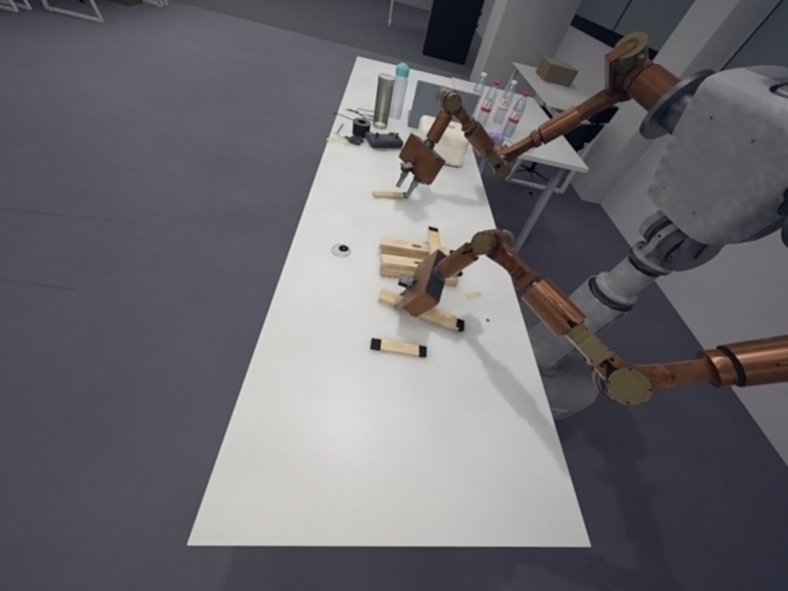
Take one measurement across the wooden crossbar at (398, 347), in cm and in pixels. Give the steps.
Actual span: about 13.8 cm
Edges: (371, 343), (427, 352)
Span in the image = sqrt((427 - 371)^2 + (352 - 343)^2) = 57 px
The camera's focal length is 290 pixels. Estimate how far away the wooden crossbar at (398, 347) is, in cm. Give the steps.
Distance from the camera = focal length * actual span / span in the image = 290 * 13.8 / 57 = 70.2 cm
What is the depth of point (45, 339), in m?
1.264
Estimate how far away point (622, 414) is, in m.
1.589
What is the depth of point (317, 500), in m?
0.497
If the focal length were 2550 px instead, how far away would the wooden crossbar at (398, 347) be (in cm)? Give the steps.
Distance from the camera = focal length * actual span / span in the image = 2550 * 13.8 / 57 = 617.4 cm
